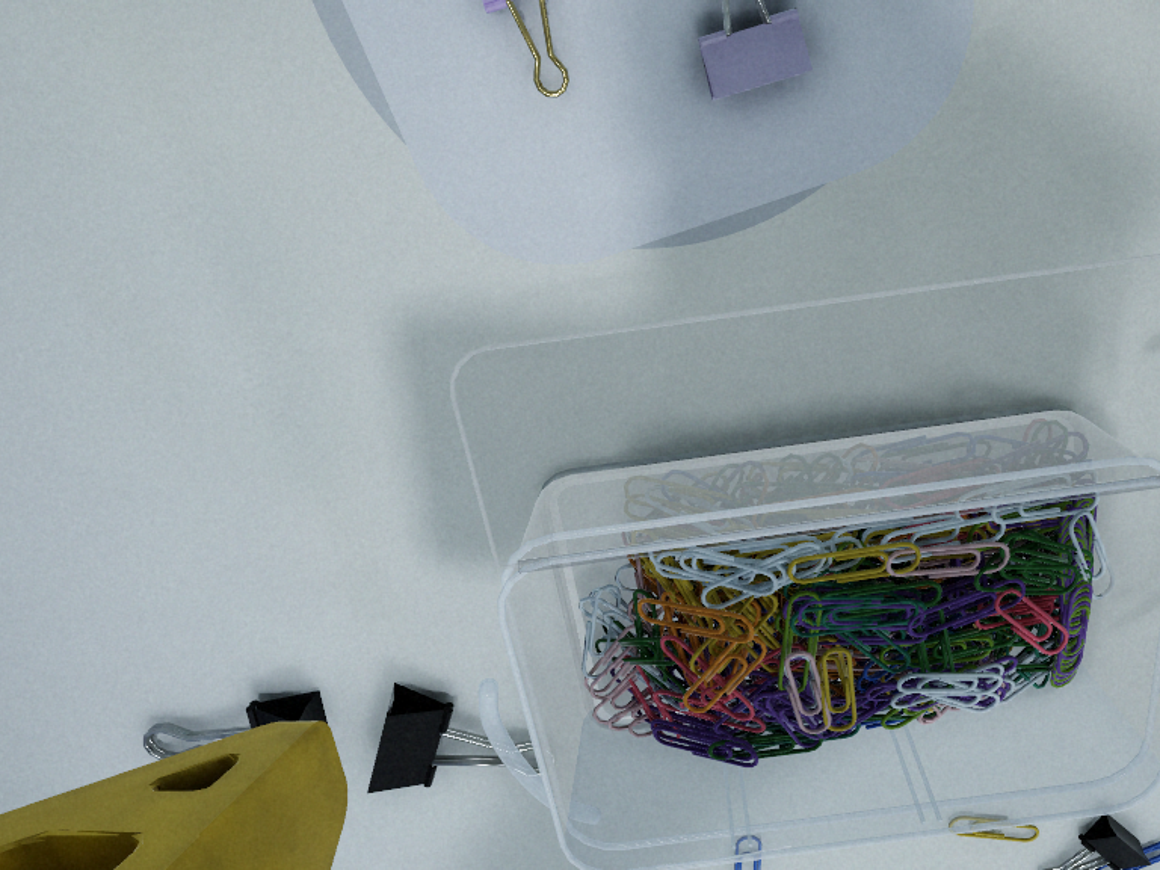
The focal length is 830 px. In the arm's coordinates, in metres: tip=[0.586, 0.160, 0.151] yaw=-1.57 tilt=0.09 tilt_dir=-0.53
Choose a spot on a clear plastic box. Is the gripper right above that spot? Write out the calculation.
Clear plastic box: at (725, 425)
Going straight down, the gripper lands at: (715, 471)
Offset right in the picture ~ 0.002 m
Offset up in the picture ~ 0.009 m
Picture right, in the arm's axes = (cos(yaw), sin(yaw)) = (cos(-1.57), sin(-1.57)) = (0.001, -1.000)
Picture up, in the arm's axes = (-sin(yaw), cos(yaw)) = (1.000, 0.001)
Move = offset right * picture right + offset up * picture up = 0.002 * (0.001, -1.000) + 0.009 * (1.000, 0.001) = (0.009, -0.002) m
Target = tip + move = (0.586, 0.160) + (0.009, -0.002) = (0.595, 0.158) m
Length of the move = sqrt(0.009**2 + (-0.002)**2) = 0.009 m
Lined up (within 0.02 m)? 0.009 < 0.02, so yes
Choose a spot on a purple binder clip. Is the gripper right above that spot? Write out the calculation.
Purple binder clip: at (731, 70)
Going straight down, the gripper lands at: (715, 471)
Offset right in the picture ~ 0.005 m
Offset up in the picture ~ 0.067 m
Picture right, in the arm's axes = (cos(yaw), sin(yaw)) = (cos(-1.57), sin(-1.57)) = (0.001, -1.000)
Picture up, in the arm's axes = (-sin(yaw), cos(yaw)) = (1.000, 0.001)
Move = offset right * picture right + offset up * picture up = 0.005 * (0.001, -1.000) + 0.067 * (1.000, 0.001) = (0.067, -0.005) m
Target = tip + move = (0.586, 0.160) + (0.067, -0.005) = (0.653, 0.155) m
Length of the move = sqrt(0.067**2 + (-0.005)**2) = 0.067 m
Lined up (within 0.02 m)? 0.067 >= 0.02, so no
